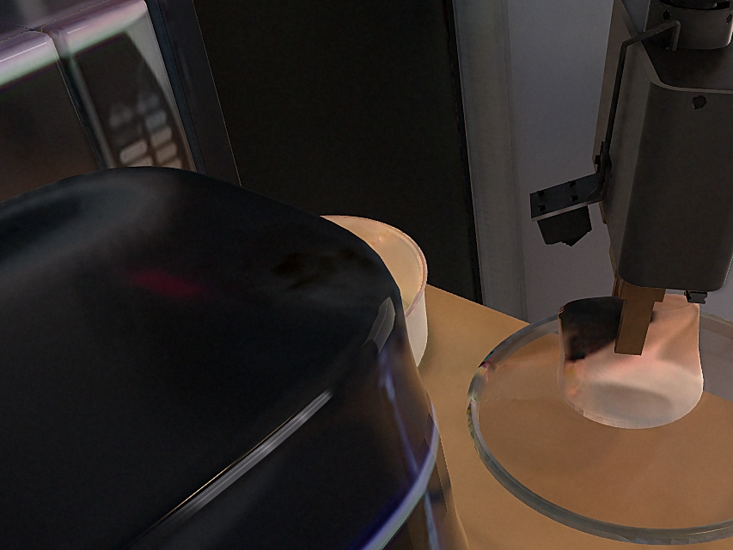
- closest to cam between the glass pot lid at (690, 457) and the spot at pixel (625, 237)?
- The nearer one is the spot at pixel (625, 237).
- What is the distance between the camera and the spot at pixel (387, 272)?
- That's 0.320 meters.
- Work out whether the spot at pixel (679, 70) or the spot at pixel (229, 190) is the more distant one.
- The spot at pixel (229, 190) is further.
- how far between the glass pot lid at (690, 457) and the spot at pixel (679, 70)
- Roughly 0.197 meters.
- Give me the range from the camera to the spot at pixel (87, 262).
- It's about 0.351 meters away.
- In this picture, how far from the camera is the spot at pixel (196, 313)?
- Roughly 0.310 meters.
